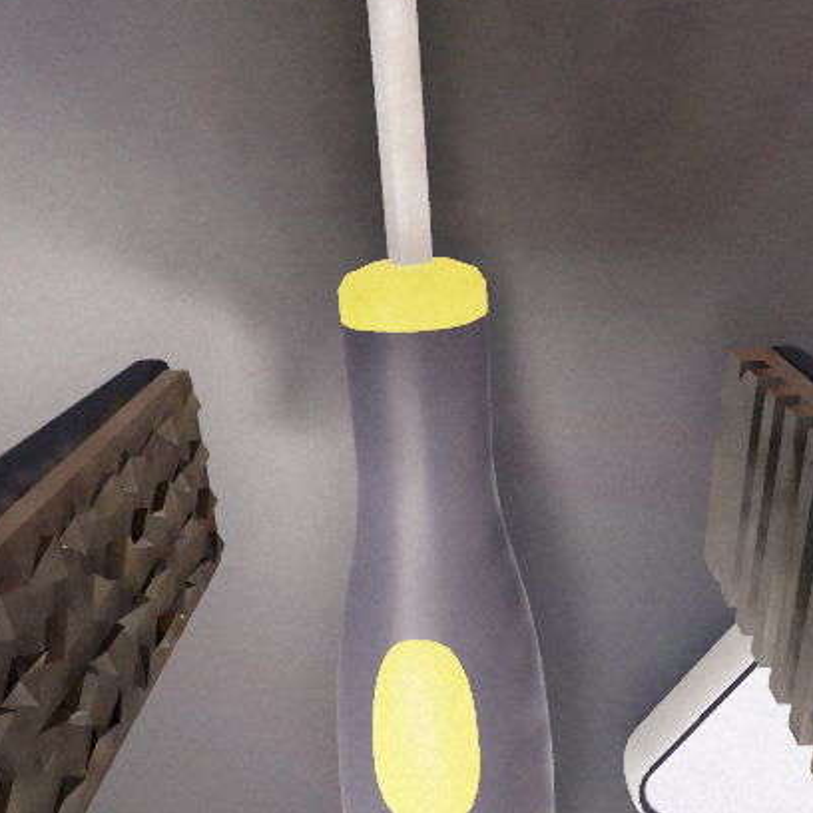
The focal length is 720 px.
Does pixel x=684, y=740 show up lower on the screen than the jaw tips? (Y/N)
Y
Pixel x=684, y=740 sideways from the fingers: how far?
Right by 3 cm
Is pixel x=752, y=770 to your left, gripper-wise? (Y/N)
N
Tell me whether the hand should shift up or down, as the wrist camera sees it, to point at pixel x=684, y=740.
Down
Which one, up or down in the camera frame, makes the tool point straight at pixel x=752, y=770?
Down
